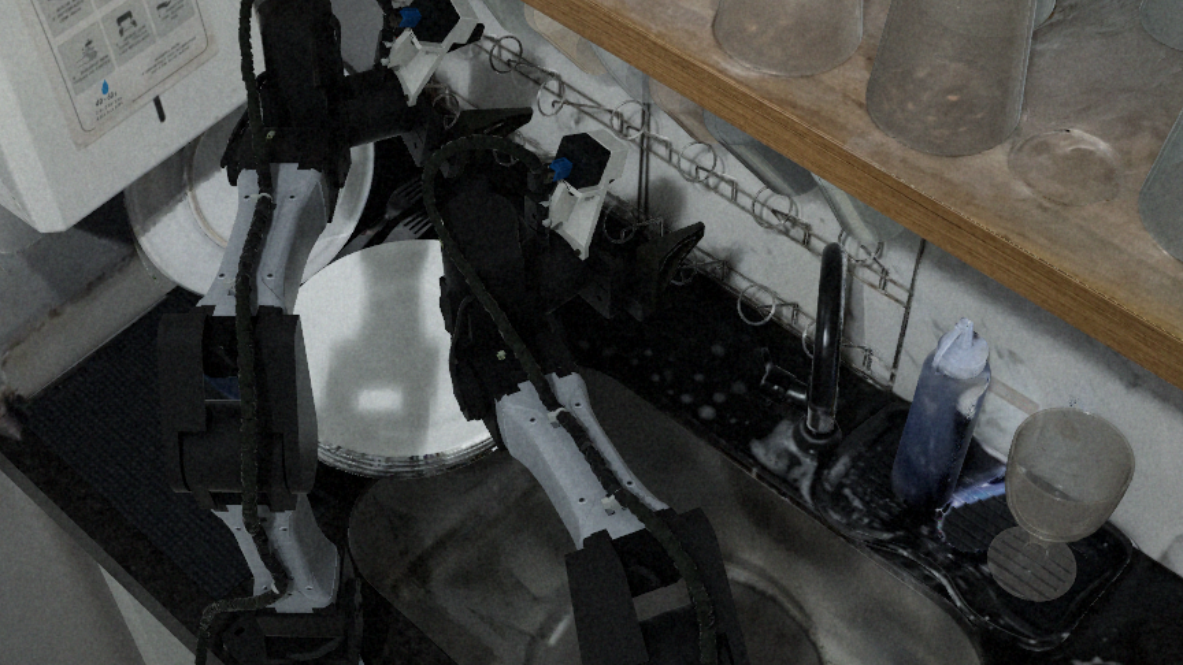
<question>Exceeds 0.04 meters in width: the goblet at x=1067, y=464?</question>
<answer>yep</answer>
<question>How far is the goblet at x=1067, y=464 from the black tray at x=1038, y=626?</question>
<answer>approx 0.14 meters</answer>
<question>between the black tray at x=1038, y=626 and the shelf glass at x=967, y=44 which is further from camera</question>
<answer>The black tray is the farther one.</answer>
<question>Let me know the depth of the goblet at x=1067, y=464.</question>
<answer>Roughly 1.37 meters from the viewpoint.</answer>
